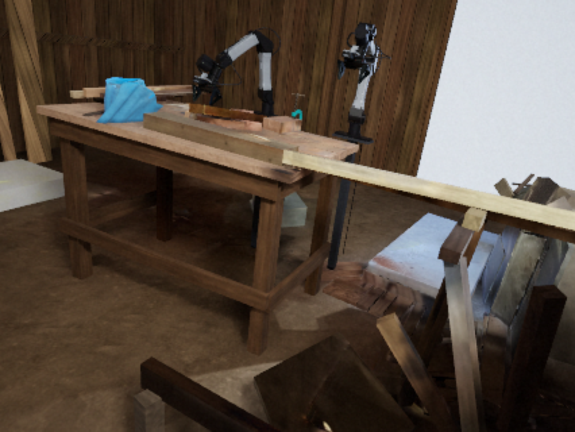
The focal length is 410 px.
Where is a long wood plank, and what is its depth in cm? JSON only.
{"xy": [186, 130], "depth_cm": 162.1}
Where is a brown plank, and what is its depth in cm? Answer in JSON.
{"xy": [203, 110], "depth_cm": 178.6}
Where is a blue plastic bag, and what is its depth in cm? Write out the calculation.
Position in the image: (128, 104)
Endpoints: (129, 78), (129, 122)
Size in pixels = 122 − 78 = 44 px
True size ≈ 19.5 cm
Depth = focal length × true size ÷ size in pixels = 410 × 19.5 ÷ 44 = 181.7 cm
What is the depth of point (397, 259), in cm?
254.4
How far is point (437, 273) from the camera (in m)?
2.46
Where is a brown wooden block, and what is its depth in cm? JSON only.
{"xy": [269, 124], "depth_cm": 206.7}
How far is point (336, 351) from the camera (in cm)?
161.1
